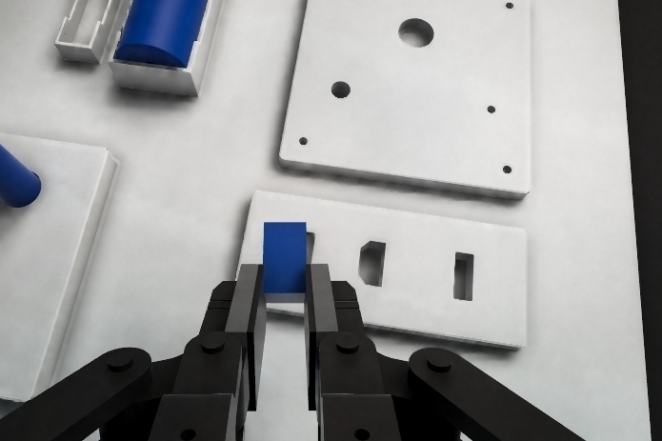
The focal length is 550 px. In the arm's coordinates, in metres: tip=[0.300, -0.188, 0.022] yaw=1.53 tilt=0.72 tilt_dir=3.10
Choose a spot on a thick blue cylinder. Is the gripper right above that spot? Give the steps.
Thick blue cylinder: pixel (152, 13)
Where the gripper would land: (288, 336)
Gap right in the picture ≈ -0.059 m
Gap up in the picture ≈ 0.134 m
Picture right, in the arm's axes = (cos(yaw), sin(yaw)) = (cos(1.53), sin(1.53)) = (0.041, 0.999)
Picture up, in the arm's axes = (-sin(yaw), cos(yaw)) = (-0.999, 0.041)
Move = gap right × picture right + gap up × picture up = -0.059 × (0.041, 0.999) + 0.134 × (-0.999, 0.041) = (-0.136, -0.053) m
Target = tip + move = (0.300, -0.188) + (-0.136, -0.053) = (0.164, -0.241) m
Distance to move = √((-0.136)² + (-0.053)²) = 0.146 m
Lined up (within 0.02 m)? 0.146 ≥ 0.02, so no
